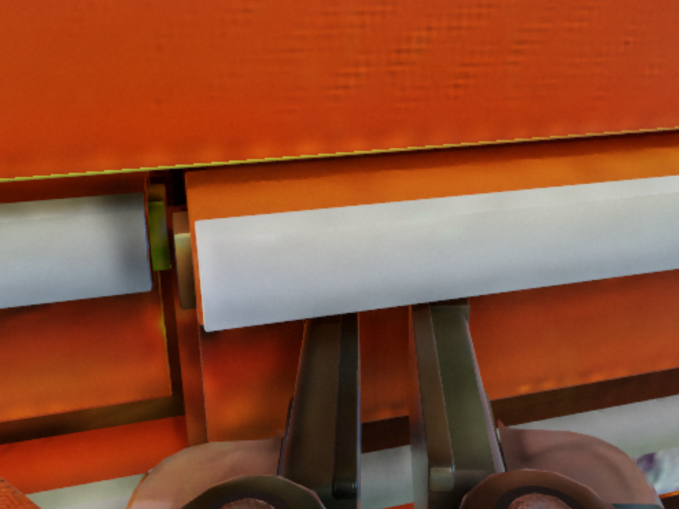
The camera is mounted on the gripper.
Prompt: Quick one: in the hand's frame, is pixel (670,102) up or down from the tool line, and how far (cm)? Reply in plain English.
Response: The up/down move of the end effector in its own frame that lines it up with pixel (670,102) is 3.3 cm up.

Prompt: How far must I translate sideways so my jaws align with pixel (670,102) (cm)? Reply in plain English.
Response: Laterally, pixel (670,102) lies away from the gripper tips by 3.6 cm to the right.

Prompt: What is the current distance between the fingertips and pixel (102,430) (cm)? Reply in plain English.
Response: Pixel (102,430) lies roughly 4.8 cm from the fingertips.

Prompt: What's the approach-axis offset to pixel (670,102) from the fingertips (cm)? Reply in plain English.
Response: The fingertips would draw even with pixel (670,102) after a forward move of 0.6 cm.

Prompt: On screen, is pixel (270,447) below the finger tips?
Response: Yes.

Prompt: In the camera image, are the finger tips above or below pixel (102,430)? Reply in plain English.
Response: The finger tips appear above pixel (102,430) in the camera image.

